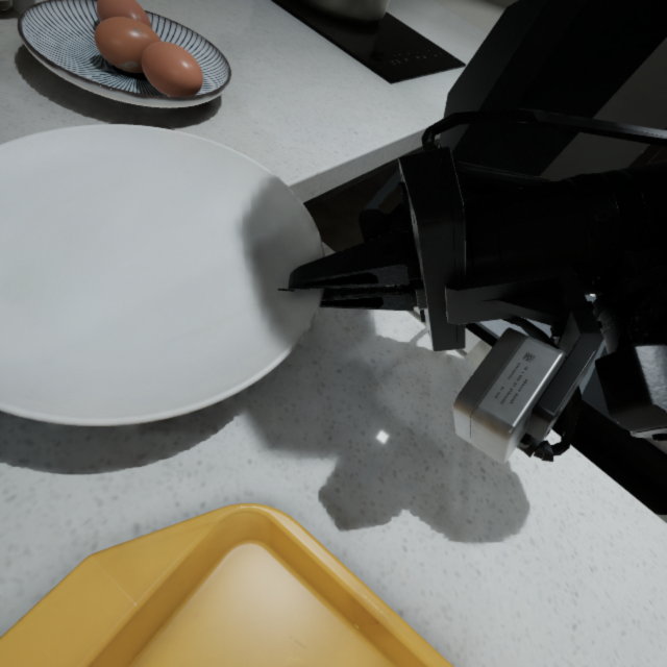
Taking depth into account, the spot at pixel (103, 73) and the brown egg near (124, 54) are 2.9 cm apart.
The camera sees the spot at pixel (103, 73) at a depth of 37.3 cm.
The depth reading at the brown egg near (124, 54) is 36.2 cm.
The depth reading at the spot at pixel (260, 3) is 64.8 cm.
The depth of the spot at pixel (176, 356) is 19.5 cm.
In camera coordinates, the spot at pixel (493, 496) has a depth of 25.9 cm.
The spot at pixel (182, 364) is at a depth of 19.3 cm.
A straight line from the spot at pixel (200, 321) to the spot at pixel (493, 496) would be 21.4 cm long.
